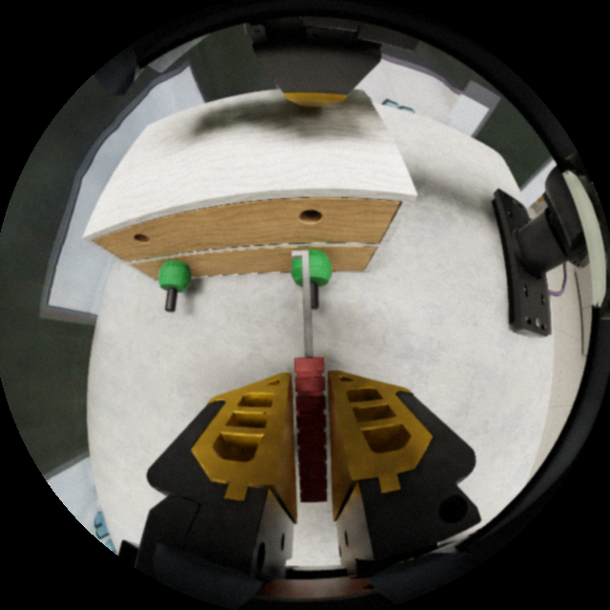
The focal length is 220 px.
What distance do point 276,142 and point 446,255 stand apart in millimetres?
186

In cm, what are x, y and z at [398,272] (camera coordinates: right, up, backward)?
(8.4, 3.0, -18.0)

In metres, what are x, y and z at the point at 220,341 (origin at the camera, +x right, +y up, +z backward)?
(-0.071, -0.031, -0.170)

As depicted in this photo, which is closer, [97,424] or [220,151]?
[220,151]

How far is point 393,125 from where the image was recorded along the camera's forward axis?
24.2 cm

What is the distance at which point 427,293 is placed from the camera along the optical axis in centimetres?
17.5

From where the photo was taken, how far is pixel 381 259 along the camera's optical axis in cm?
18.3

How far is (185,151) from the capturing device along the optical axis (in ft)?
0.324

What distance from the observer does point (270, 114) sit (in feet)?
0.341

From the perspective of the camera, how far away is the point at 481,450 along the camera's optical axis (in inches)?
5.22

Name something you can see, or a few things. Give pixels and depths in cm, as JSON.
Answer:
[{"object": "hook", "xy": [312, 459], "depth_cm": 7.4}, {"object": "wooden box", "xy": [229, 193], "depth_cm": 8.6}]

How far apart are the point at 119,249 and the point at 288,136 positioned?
14.0 centimetres

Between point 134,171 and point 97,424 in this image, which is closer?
point 134,171

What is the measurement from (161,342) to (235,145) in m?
0.177

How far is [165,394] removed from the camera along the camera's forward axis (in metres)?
0.160

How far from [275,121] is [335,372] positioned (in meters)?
0.148

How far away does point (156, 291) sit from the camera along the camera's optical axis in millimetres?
184

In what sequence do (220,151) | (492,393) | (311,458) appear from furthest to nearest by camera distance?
(492,393), (220,151), (311,458)
